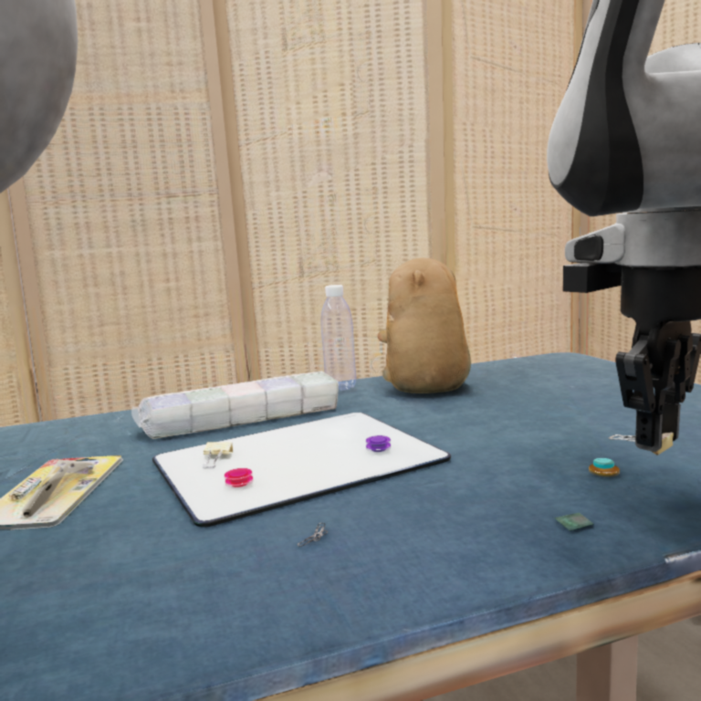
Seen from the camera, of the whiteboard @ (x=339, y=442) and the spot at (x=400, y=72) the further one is the spot at (x=400, y=72).
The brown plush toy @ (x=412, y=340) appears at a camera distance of 0.97 meters.
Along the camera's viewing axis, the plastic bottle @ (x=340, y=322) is 1.04 meters out.
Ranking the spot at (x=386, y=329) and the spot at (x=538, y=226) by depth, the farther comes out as the spot at (x=538, y=226).
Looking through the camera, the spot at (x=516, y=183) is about 1.57 meters away.
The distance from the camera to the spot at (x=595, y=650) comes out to 0.96 meters.
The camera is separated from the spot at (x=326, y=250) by 1.50 meters.
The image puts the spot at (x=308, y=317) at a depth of 1.54 meters.
